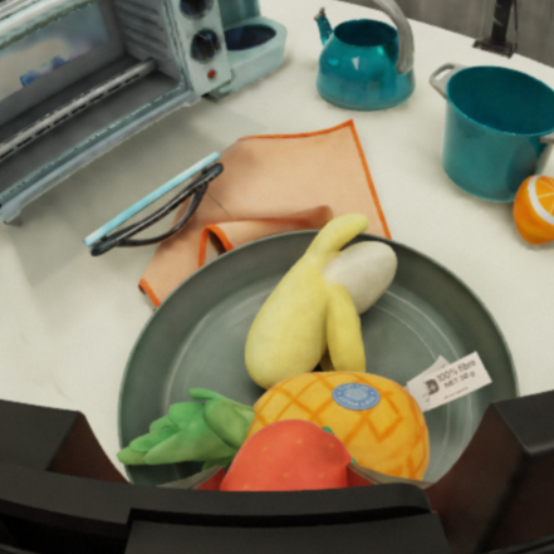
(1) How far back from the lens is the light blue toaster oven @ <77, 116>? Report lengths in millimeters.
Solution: 456 mm.
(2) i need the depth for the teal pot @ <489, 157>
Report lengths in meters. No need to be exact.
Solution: 0.33 m.
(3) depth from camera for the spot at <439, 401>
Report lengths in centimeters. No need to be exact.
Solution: 23 cm.
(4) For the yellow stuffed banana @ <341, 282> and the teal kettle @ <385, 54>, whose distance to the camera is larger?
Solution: The teal kettle.
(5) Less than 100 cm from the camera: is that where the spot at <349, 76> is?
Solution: Yes.
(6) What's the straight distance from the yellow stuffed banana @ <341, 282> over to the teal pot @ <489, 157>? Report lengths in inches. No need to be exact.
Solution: 7 in.
